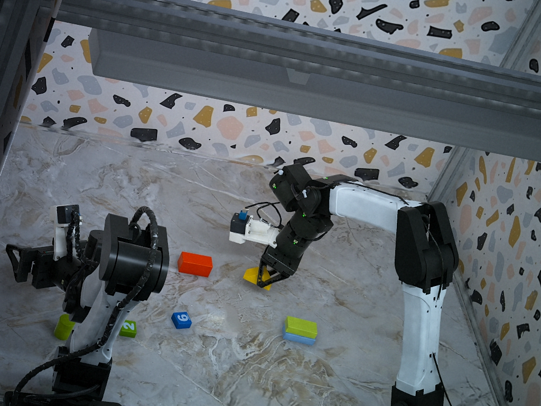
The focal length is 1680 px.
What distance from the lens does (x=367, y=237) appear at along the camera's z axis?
340.7 centimetres

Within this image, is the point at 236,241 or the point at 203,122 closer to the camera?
the point at 236,241

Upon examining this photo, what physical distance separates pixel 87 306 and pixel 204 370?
362mm

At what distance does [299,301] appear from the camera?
3180 millimetres

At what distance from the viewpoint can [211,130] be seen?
341.7 centimetres

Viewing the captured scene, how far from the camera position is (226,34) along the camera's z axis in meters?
1.922

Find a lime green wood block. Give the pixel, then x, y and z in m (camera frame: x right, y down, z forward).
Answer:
(297, 329), at (0.050, 0.231, 3.073)

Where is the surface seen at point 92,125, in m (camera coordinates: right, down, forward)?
(-0.356, -0.154, 3.347)

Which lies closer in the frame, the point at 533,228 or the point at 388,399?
the point at 388,399

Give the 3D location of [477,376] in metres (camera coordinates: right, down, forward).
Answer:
(0.397, 0.332, 3.208)

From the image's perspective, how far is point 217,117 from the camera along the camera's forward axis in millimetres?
3396

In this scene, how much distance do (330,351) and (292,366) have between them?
10.2cm

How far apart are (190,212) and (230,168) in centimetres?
19.1

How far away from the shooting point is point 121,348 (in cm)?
291.4

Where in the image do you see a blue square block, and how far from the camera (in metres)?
(185, 322), 2.998 metres

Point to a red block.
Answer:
(192, 266)

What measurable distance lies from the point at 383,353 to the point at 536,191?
45.6 cm

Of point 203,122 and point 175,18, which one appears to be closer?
point 175,18

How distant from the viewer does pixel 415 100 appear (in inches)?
80.91

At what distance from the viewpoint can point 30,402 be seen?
269.5 centimetres
